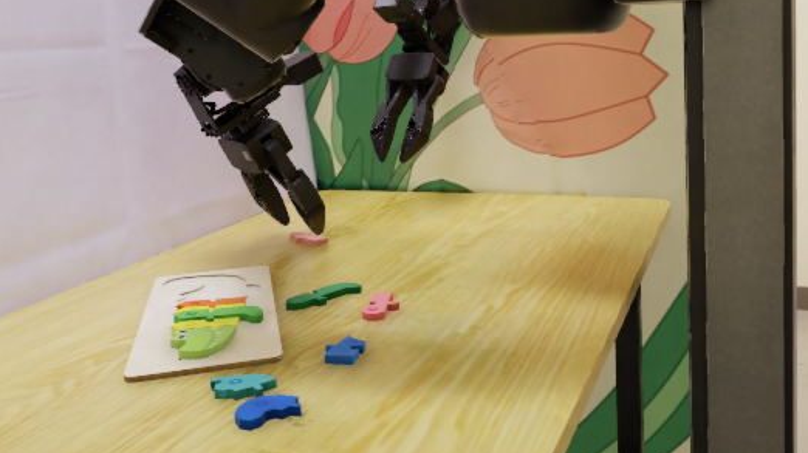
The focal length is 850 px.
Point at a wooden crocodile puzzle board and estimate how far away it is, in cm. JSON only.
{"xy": [262, 345], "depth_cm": 74.4}
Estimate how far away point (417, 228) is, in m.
1.187
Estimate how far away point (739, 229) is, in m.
0.793
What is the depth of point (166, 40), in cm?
75.5
